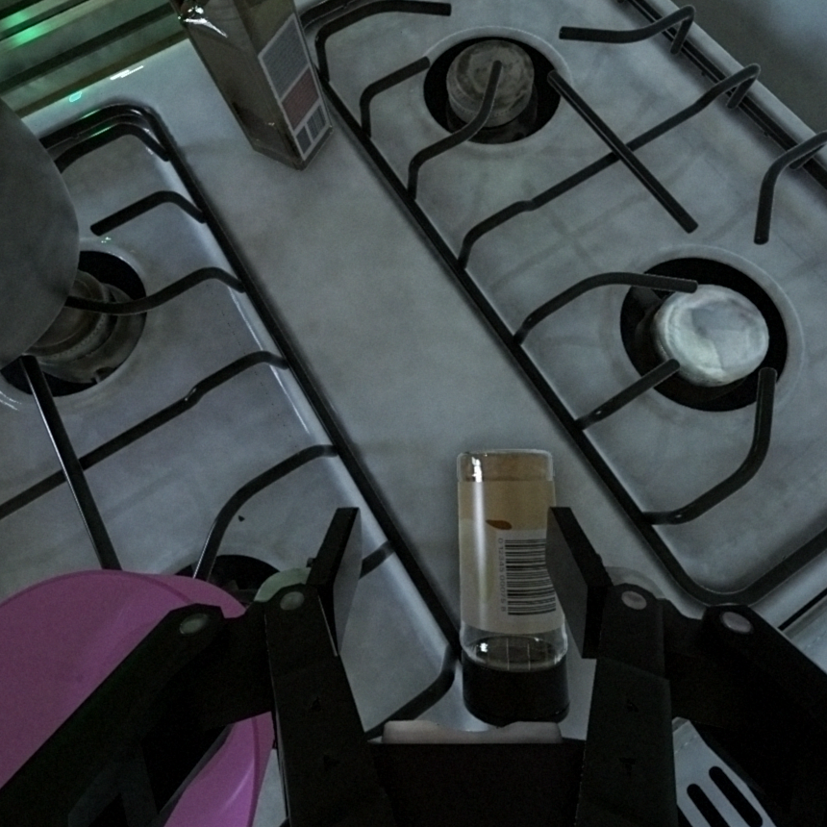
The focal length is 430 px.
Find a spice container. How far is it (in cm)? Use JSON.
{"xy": [509, 492], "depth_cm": 18.1}
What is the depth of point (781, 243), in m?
0.284
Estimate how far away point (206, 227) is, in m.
0.283
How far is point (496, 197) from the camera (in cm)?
29.9
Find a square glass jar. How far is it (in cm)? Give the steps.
Pixel: (256, 82)
Opposite edges: (204, 65), (297, 12)
Size in pixels = sqrt((297 - 204)^2 + (65 - 12)^2) = 107 px
True size ≈ 5.4 cm
Distance = focal length * true size / size in pixels = 430 * 5.4 / 107 = 21.7 cm
